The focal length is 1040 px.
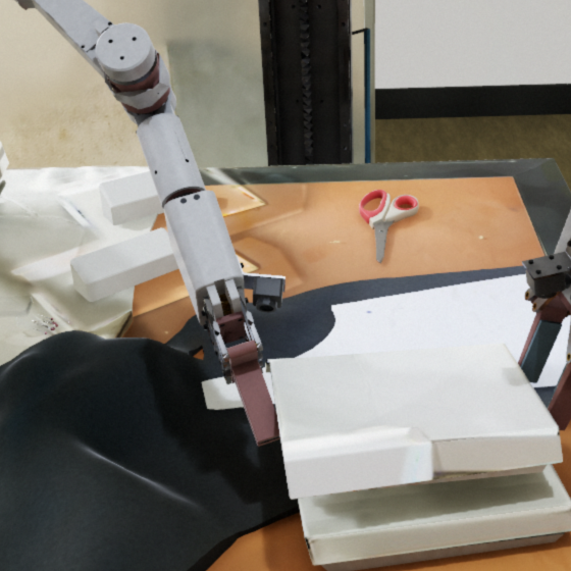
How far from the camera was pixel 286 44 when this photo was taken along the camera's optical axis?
1.663 metres

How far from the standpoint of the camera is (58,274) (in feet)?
3.925

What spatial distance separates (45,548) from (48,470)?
68 mm

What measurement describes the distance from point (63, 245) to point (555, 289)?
26.40 inches

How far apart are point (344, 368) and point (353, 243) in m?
0.398

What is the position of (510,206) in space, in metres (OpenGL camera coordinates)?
(0.282, 0.099, -1.304)

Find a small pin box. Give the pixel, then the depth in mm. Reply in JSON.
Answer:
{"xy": [45, 316], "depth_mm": 1111}

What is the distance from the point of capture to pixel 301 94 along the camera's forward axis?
170.1cm

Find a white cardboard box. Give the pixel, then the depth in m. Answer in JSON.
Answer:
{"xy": [483, 427], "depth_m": 0.772}

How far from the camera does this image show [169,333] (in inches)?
42.58

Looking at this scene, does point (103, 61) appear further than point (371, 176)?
No

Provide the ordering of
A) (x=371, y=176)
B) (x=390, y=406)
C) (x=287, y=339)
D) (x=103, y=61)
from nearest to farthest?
(x=390, y=406) < (x=103, y=61) < (x=287, y=339) < (x=371, y=176)

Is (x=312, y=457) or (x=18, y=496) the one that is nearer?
(x=312, y=457)

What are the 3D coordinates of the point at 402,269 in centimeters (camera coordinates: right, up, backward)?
(13.2, 1.8, -117.7)

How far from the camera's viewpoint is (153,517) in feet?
2.603

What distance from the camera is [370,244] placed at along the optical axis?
1.232 meters

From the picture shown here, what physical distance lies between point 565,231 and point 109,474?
1.322 feet

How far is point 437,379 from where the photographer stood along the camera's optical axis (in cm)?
84.2

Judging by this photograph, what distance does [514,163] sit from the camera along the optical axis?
141.5cm
